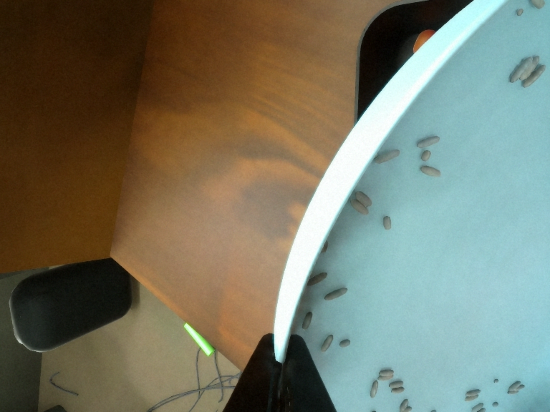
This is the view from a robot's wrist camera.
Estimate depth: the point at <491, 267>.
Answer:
It's roughly 12.4 cm from the lens.
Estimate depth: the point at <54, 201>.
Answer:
It's roughly 40.6 cm from the lens.
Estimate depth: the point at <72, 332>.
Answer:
It's roughly 152.7 cm from the lens.
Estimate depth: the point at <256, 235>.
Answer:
It's roughly 36.5 cm from the lens.
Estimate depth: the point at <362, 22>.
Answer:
It's roughly 27.8 cm from the lens.
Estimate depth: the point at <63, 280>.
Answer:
It's roughly 151.0 cm from the lens.
